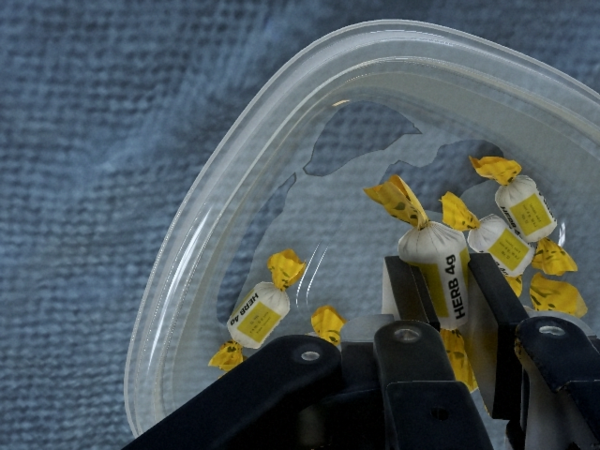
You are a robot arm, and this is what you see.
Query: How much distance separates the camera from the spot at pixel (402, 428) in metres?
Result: 0.093 m.
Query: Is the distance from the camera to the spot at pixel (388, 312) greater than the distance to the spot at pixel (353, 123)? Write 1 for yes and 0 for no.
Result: 0
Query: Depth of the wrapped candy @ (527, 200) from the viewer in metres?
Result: 0.255 m.
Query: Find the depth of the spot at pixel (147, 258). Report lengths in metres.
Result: 0.258 m.
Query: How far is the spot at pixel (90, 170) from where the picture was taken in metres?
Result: 0.241 m.
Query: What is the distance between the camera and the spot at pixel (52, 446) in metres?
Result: 0.275 m.
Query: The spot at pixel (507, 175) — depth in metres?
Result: 0.251 m.
